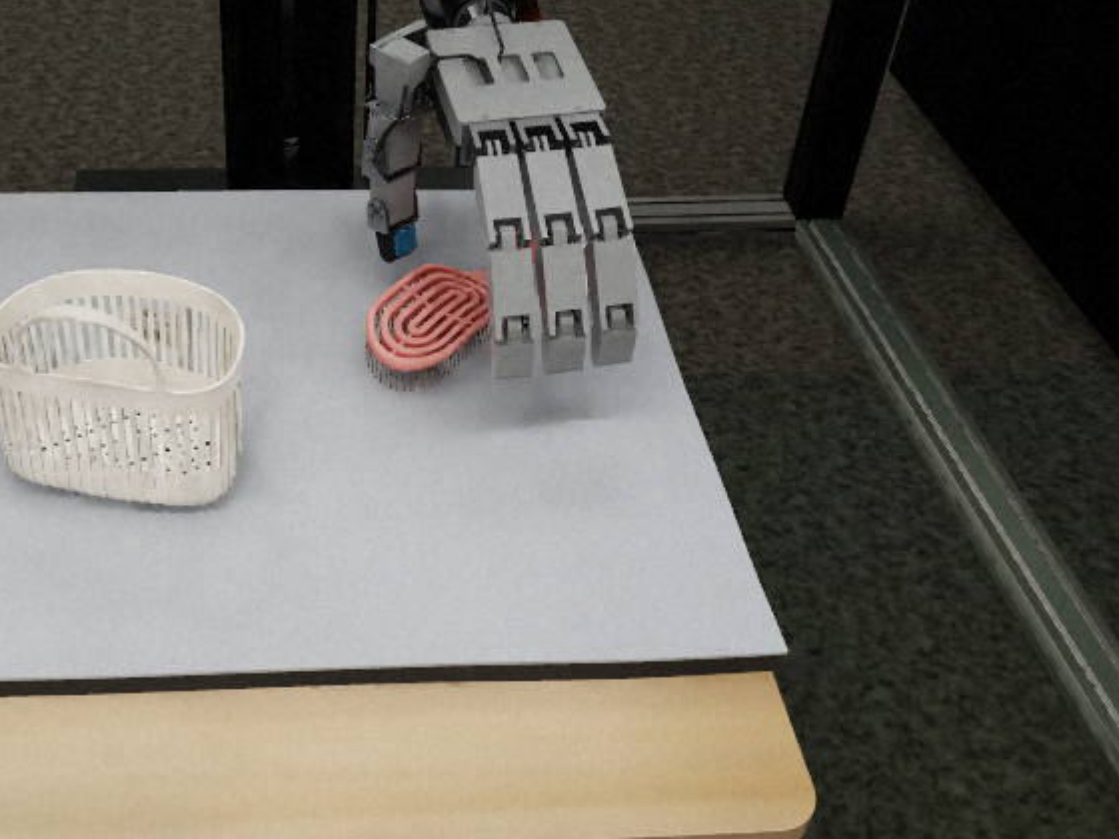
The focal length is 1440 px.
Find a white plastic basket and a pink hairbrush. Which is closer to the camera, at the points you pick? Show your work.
White plastic basket: at (68, 408), depth ~ 86.0 cm
Pink hairbrush: at (450, 300), depth ~ 103.3 cm
Compare the depths: 86.0 < 103.3
Closer to the camera: white plastic basket
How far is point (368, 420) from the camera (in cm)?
97.9
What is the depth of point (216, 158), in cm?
251.6
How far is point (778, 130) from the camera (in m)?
2.662
